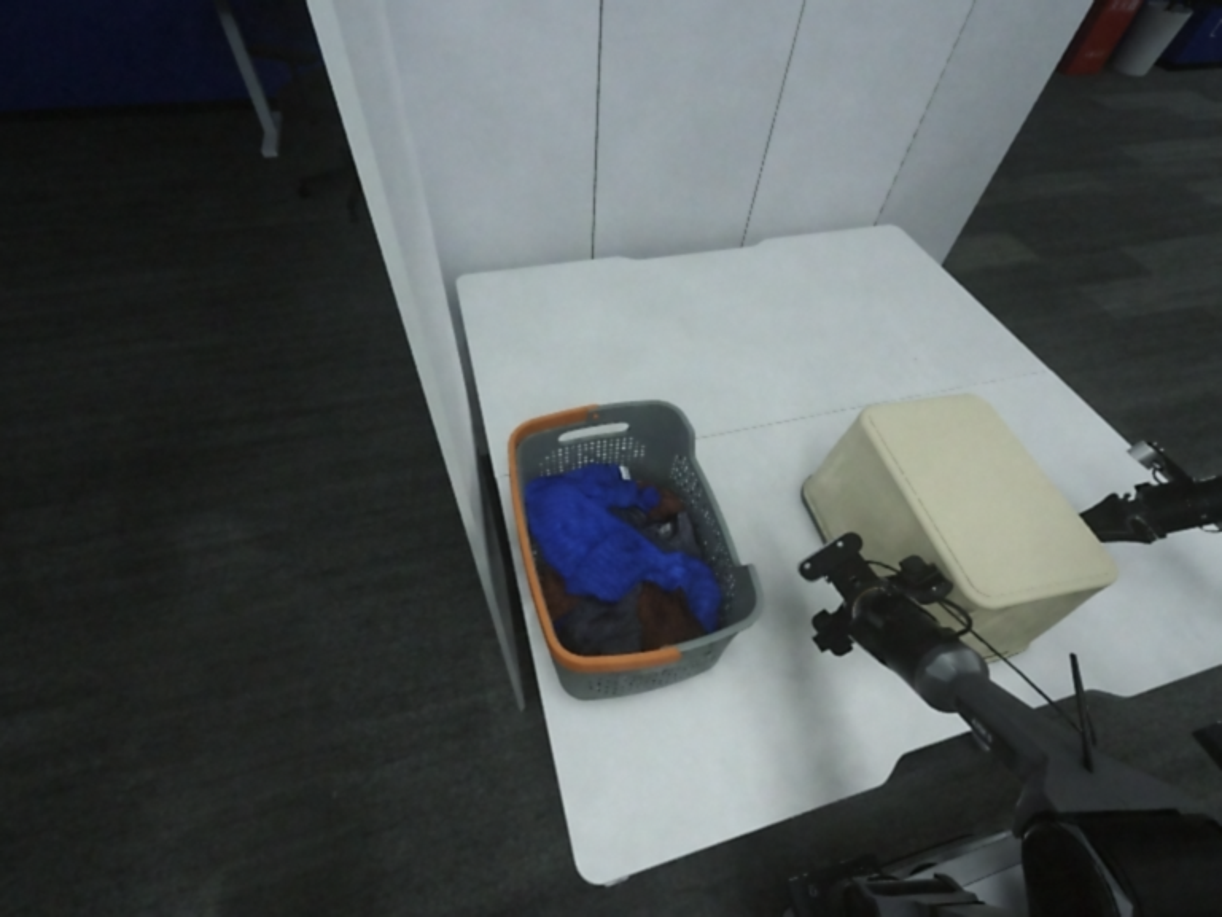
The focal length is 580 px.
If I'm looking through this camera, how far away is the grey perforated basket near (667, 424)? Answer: 87.9 cm.
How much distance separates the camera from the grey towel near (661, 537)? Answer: 86.2 cm.
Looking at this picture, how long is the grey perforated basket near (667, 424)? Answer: 40.1 cm.
